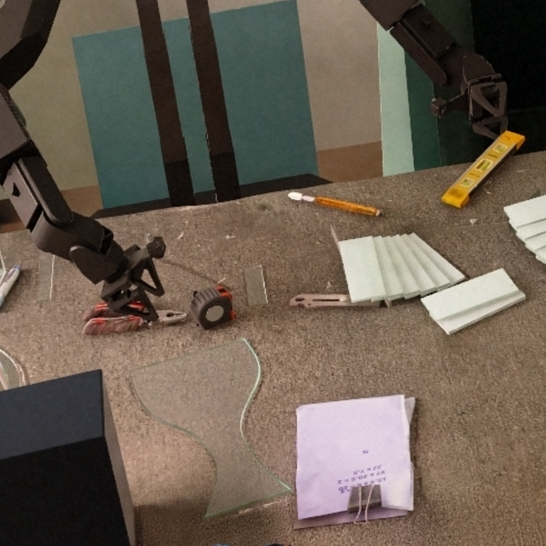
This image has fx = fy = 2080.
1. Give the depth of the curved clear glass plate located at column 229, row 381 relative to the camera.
345 centimetres
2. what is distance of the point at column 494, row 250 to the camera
363 centimetres
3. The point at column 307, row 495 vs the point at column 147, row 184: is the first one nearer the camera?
Yes
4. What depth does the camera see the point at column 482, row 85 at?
391 centimetres
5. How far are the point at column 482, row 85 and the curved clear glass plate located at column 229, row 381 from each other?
85 centimetres
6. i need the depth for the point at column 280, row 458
331 centimetres
